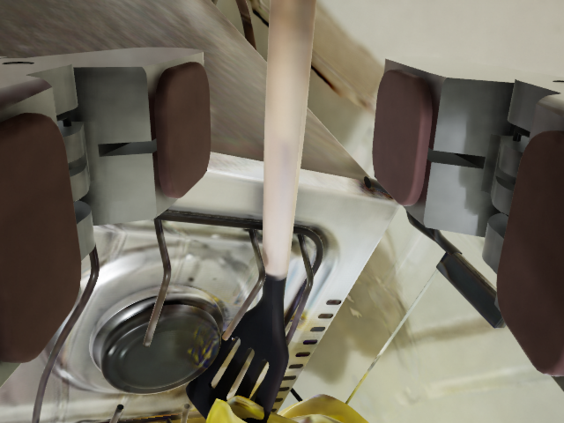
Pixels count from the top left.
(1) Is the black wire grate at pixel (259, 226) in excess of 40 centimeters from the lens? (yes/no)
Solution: no
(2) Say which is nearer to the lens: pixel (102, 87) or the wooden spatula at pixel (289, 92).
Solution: pixel (102, 87)
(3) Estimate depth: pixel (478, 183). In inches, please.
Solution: about 4.2 inches
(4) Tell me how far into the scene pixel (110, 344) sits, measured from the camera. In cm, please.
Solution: about 28.6 centimeters
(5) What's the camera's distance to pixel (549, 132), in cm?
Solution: about 6.5 centimeters
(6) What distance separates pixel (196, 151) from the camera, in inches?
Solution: about 5.1 inches
